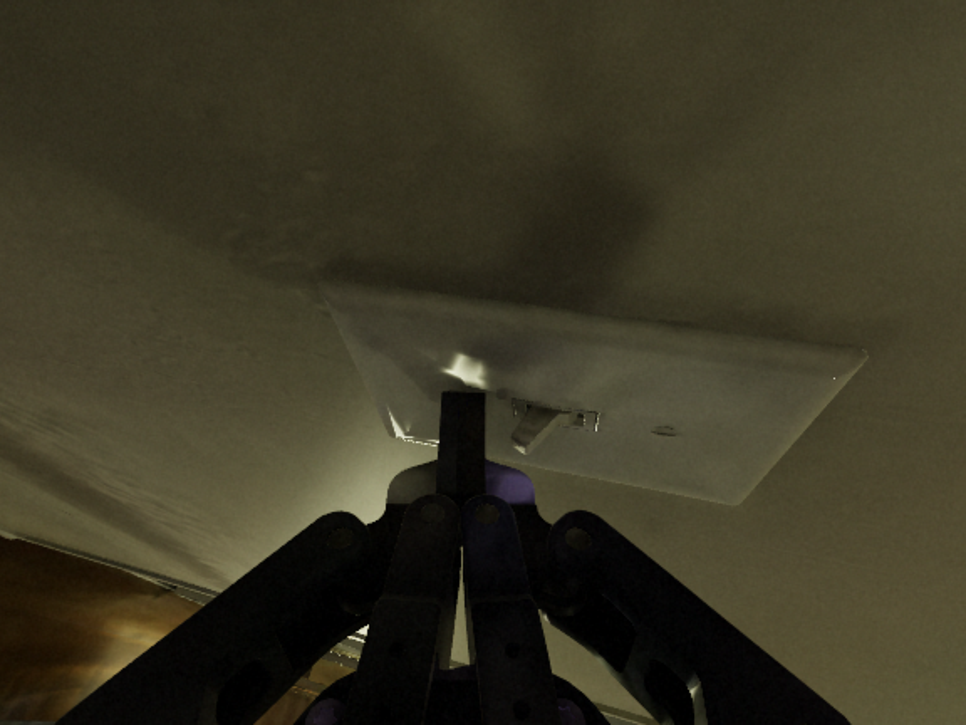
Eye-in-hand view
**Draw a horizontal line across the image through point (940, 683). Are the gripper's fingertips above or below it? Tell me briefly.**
In the image, the gripper's fingertips are above point (940, 683).

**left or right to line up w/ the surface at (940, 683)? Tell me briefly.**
Looks like right.

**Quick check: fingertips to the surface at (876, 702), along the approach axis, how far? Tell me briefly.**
3.3 cm from the fingertips.

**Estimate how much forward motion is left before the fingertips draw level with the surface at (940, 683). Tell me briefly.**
Still 0.8 cm.

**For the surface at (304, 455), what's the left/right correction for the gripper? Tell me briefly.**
7.9 cm left, more or less.

